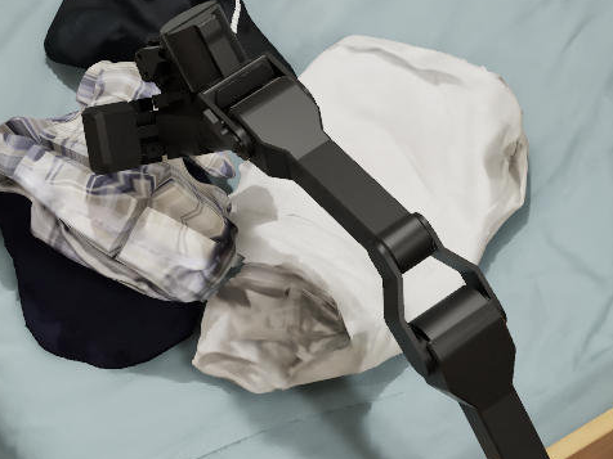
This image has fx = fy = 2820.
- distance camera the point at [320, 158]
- approximately 2.36 meters
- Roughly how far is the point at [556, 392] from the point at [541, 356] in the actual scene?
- approximately 0.04 meters
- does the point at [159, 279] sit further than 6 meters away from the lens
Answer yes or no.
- no
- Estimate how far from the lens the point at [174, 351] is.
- approximately 2.73 meters
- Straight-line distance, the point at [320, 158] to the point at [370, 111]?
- approximately 0.41 meters
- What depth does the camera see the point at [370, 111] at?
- approximately 2.76 meters
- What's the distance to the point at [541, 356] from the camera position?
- approximately 2.72 meters
